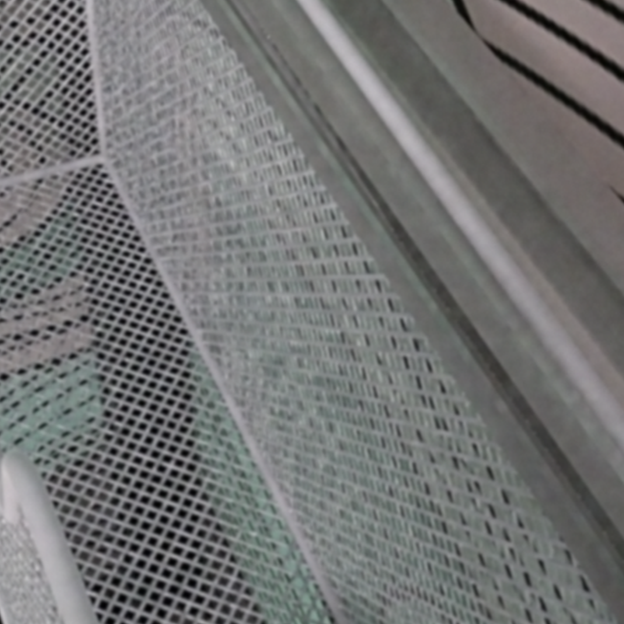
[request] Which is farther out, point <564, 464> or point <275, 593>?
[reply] point <275, 593>
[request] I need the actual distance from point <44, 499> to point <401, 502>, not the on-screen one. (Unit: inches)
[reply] 4.4
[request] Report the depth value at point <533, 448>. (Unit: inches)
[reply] 7.6
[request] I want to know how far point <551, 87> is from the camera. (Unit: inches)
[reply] 9.4
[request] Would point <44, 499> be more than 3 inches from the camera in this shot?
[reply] Yep.
